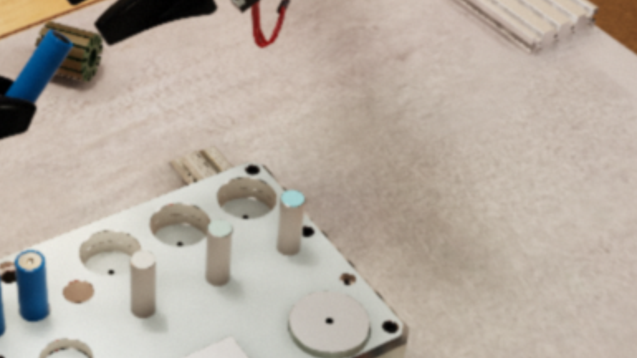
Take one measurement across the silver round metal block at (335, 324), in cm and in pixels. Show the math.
Physical size ≈ 5.1 cm
Edge pixels: (288, 324), (370, 324)
Apparent size = 370 − 288 = 82 px
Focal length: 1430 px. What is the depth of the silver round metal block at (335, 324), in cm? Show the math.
Distance from the camera = focal length × physical size ÷ apparent size = 1430 × 5.1 ÷ 82 = 88.9 cm
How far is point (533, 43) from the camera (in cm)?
119.8
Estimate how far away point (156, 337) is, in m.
0.874
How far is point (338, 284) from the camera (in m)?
0.911
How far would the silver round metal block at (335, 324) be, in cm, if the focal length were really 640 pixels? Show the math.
Distance from the camera = focal length × physical size ÷ apparent size = 640 × 5.1 ÷ 82 = 39.8 cm
